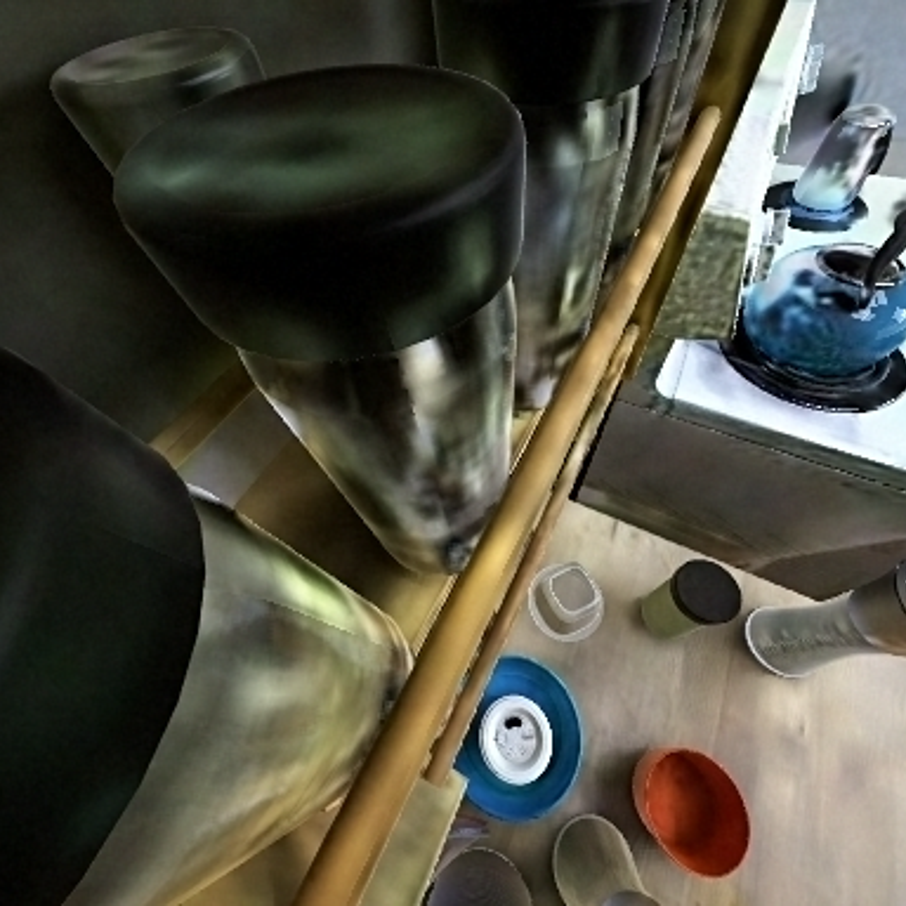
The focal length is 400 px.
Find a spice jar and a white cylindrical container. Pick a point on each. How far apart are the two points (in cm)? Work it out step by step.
Spice jar: pixel (369, 319), depth ≈ 3.7 cm
White cylindrical container: pixel (513, 739), depth ≈ 27.5 cm
Offset across the image ≈ 21.5 cm
Depth offset = 27.5 - 3.7 = 23.8 cm
Total distance = sqrt(offset across the image^2 + depth offset^2) = sqrt(21.5^2 + 23.8^2) = 32.1 cm
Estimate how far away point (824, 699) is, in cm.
36.4
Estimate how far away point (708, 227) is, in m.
0.368
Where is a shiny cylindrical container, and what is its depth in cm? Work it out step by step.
Position in the image: (850, 149)
Opposite edges: (821, 140), (874, 174)
Size in pixels = sqrt((874 - 821)^2 + (174 - 140)^2) = 63 px
Physical size ≈ 11.3 cm
Depth = focal length * physical size / size in pixels = 400 * 11.3 / 63 = 71.7 cm
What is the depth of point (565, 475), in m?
0.229
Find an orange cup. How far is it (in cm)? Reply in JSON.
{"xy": [704, 808], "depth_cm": 32.9}
